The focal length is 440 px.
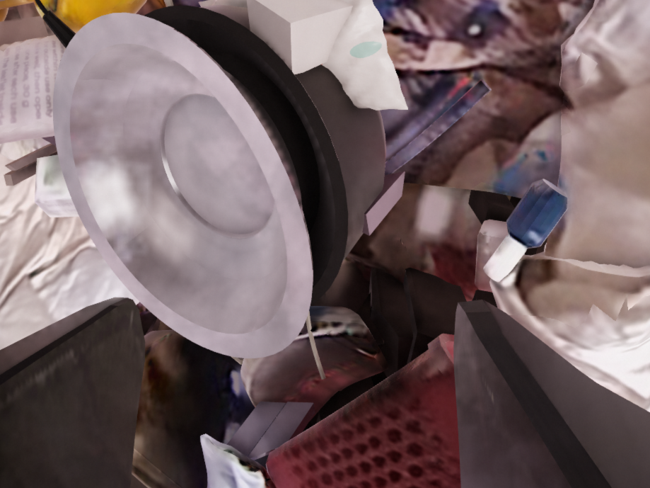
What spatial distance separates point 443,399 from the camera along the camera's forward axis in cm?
16.3

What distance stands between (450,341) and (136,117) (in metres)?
0.170

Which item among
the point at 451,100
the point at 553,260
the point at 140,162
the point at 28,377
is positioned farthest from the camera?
the point at 140,162

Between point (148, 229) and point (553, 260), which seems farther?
point (148, 229)

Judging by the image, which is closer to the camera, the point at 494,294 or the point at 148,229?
the point at 494,294

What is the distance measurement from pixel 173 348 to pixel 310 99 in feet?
0.984

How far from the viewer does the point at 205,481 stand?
0.275 meters

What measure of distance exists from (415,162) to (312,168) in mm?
61

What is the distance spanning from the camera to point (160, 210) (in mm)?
210

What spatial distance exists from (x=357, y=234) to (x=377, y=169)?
27mm

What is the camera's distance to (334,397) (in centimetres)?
28.4

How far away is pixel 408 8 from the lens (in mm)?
158

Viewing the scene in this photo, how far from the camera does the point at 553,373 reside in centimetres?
4.1

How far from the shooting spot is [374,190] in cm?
17.2

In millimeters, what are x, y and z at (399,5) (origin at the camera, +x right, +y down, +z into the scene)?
(29, -97, 158)

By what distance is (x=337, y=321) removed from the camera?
225 millimetres

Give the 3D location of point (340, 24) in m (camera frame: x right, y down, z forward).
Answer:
(0.004, -0.072, 0.132)
